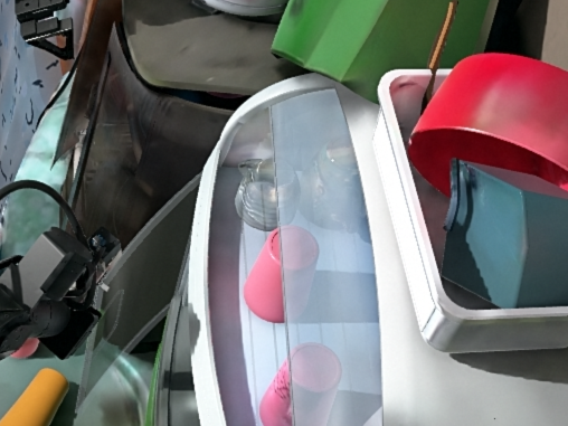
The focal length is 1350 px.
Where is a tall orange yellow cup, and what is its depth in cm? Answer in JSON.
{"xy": [46, 391], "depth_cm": 203.0}
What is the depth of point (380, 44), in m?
1.521
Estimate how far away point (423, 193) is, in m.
1.465
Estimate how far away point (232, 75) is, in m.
1.746
